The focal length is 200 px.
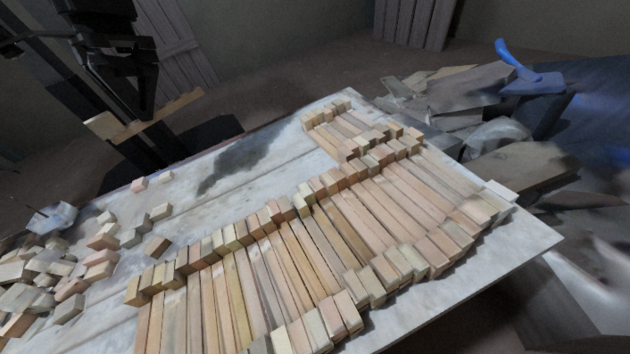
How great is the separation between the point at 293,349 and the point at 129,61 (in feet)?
1.219

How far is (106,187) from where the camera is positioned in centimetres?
78.8

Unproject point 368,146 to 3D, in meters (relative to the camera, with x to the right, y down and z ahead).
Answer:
(0.092, -0.052, 0.346)

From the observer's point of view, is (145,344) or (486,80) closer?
(145,344)

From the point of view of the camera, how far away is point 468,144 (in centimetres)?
60.5

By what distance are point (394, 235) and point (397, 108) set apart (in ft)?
2.671

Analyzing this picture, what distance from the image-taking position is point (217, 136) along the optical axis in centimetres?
87.1

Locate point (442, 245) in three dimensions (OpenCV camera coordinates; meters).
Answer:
(0.130, 0.070, 0.206)

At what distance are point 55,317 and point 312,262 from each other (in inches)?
14.31

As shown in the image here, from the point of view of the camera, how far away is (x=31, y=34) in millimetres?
203

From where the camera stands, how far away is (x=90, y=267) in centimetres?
31.9

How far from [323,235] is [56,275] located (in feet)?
1.500

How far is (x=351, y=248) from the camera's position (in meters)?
0.256

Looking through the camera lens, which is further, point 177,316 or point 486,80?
point 486,80

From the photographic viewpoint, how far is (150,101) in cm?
28.9

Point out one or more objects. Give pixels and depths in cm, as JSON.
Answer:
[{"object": "grey bag", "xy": [484, 141], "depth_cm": 56.7}, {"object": "wooden block", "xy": [7, 276], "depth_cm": 29.3}]

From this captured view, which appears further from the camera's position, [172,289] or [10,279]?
[10,279]

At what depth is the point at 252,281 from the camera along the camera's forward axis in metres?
0.248
